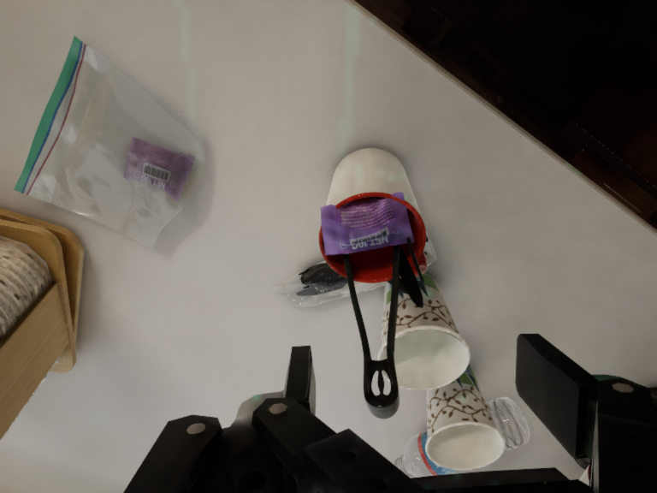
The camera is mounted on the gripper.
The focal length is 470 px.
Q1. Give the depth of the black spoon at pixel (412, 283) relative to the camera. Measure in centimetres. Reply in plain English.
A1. Roughly 38.3 centimeters.

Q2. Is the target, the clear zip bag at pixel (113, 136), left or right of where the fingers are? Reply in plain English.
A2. Left, no doubt.

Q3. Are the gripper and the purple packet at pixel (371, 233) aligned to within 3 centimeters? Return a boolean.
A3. True

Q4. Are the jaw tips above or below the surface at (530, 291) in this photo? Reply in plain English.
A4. The jaw tips appear below the surface at (530, 291) in the photo.

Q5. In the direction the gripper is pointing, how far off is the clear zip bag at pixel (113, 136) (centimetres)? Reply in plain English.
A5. About 29.9 centimeters along the axis.

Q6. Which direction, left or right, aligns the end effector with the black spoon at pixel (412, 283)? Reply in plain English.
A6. Easy: right.

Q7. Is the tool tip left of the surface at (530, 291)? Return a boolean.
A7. True

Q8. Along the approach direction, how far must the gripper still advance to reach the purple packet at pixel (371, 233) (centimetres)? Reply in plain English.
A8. 20.5 centimeters forward.

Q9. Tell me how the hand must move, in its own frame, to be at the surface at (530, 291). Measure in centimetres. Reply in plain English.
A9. Shift 21.8 centimeters right, 8.8 centimeters down and 36.2 centimeters forward.

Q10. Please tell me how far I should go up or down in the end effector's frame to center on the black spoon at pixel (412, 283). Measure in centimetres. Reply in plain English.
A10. It's 3.4 centimeters down.

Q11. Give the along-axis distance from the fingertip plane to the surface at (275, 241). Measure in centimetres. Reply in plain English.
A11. About 35.9 centimeters.

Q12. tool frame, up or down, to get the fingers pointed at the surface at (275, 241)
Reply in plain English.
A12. For pointing at the surface at (275, 241), the required vertical shift in the gripper's frame is down.

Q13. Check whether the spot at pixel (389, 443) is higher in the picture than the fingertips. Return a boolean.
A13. False.

